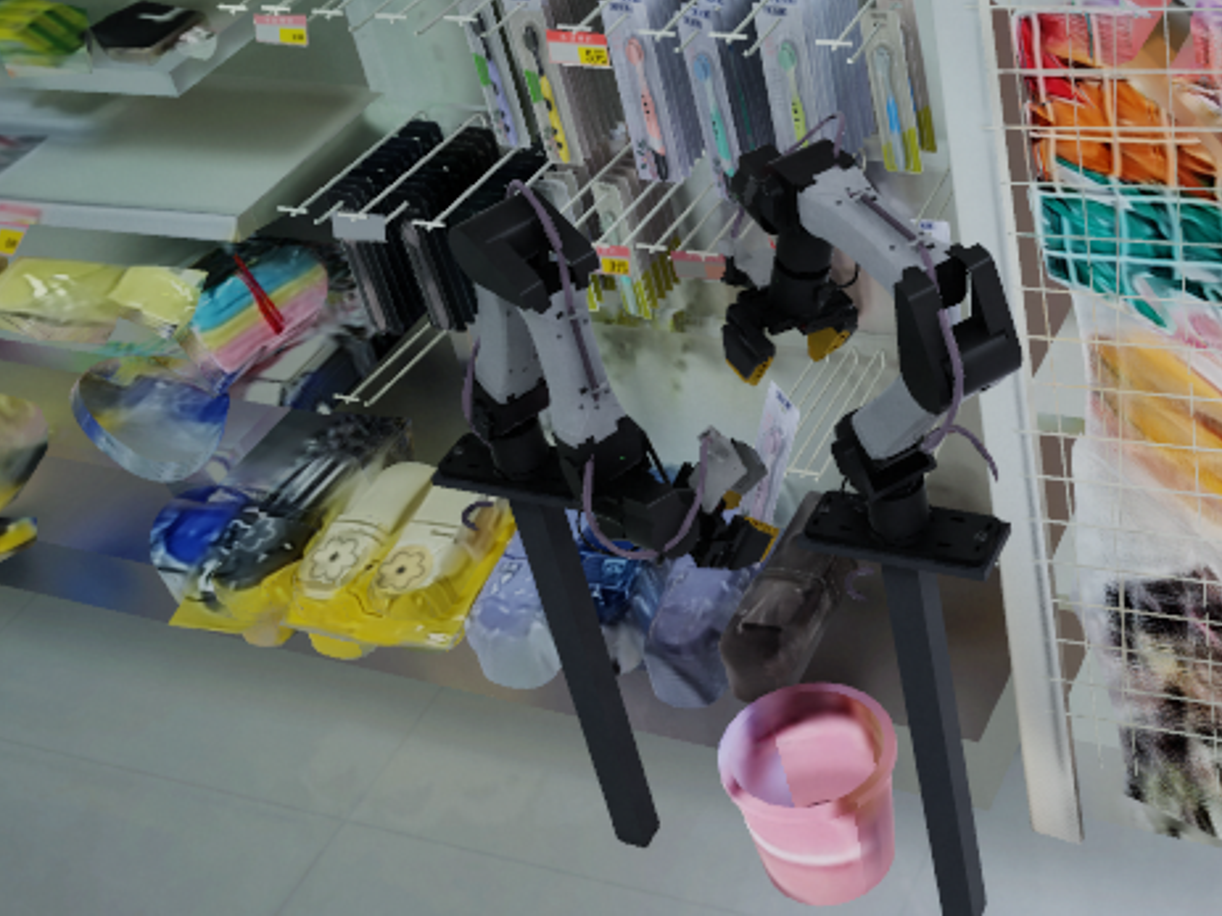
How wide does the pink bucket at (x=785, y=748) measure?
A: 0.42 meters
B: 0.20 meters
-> B
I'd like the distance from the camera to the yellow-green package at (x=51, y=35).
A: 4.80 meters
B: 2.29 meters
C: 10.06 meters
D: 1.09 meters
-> B
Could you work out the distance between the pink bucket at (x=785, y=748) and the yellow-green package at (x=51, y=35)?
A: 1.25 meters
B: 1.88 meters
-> A
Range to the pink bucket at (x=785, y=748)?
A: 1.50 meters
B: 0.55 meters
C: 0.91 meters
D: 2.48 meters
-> D
